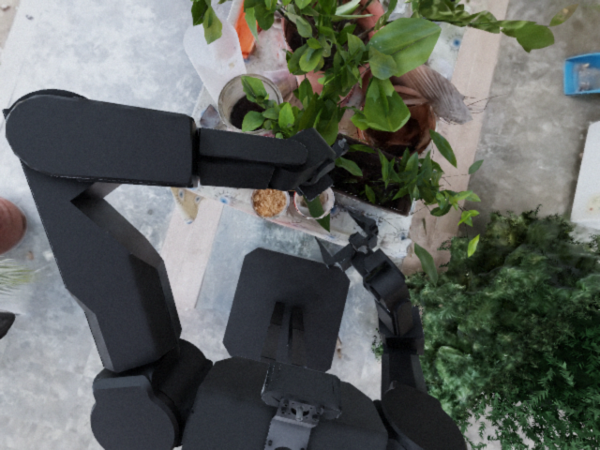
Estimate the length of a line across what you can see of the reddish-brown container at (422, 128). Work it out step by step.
True span ≈ 12.2 cm
Edges: (418, 105), (426, 144)
Span in the image = √((426 − 418)² + (144 − 105)²) = 40 px
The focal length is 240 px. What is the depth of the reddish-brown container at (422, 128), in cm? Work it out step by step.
Depth = focal length × true span / span in the image = 240 × 12.2 / 40 = 73.2 cm
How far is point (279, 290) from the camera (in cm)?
134.6
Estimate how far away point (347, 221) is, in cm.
81.8
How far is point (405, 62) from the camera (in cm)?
47.1
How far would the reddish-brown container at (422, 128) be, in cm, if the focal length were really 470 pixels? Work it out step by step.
Depth = focal length × true span / span in the image = 470 × 12.2 / 40 = 143.3 cm
